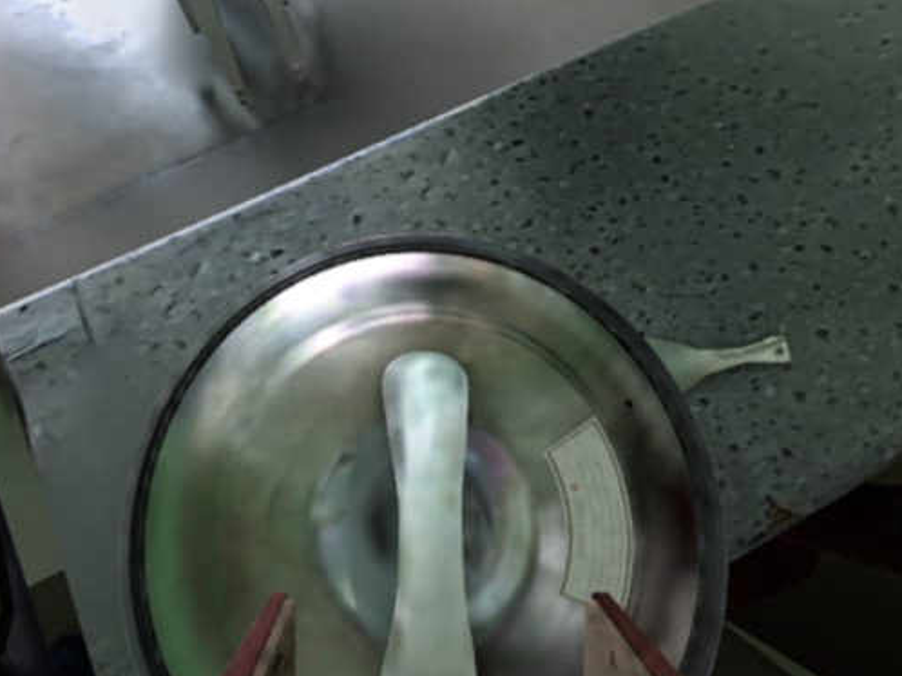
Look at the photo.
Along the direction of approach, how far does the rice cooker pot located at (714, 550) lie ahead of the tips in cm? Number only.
11.7
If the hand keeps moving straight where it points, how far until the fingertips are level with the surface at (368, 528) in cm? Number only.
9.9
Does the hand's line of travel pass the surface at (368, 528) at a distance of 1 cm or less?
no
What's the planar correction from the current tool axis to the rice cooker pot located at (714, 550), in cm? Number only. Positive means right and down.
14.9, 4.2
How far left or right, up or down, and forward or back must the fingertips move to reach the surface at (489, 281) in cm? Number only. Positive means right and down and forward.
3.9, -9.5, 13.1
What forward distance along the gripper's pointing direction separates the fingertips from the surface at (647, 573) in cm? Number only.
9.5
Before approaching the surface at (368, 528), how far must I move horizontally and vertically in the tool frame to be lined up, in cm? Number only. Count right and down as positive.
-2.3, 2.2
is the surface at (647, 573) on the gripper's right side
yes
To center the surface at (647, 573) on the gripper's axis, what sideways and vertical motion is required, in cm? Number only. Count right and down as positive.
10.2, 4.0
